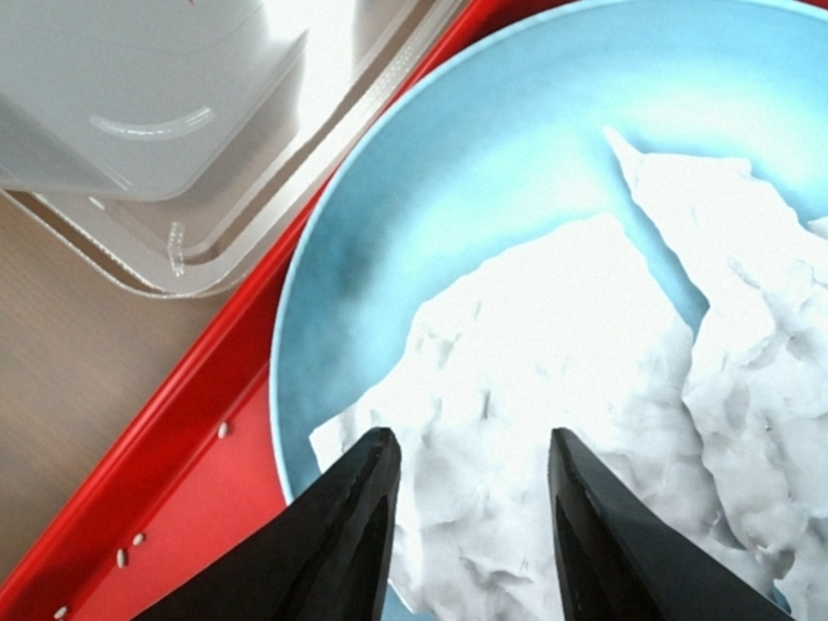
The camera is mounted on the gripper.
From where the picture was taken, the spot at pixel [763, 61] is about 4 inches away.
The Euclidean distance from the gripper fingertips to the spot at pixel [800, 425] is 3 inches.
The lateral offset of the spot at pixel [763, 61] from the gripper fingertips is 3 inches to the right.
To bring the jaws onto the spot at pixel [763, 61] vertically in the wrist view, the gripper should travel 3 inches up.
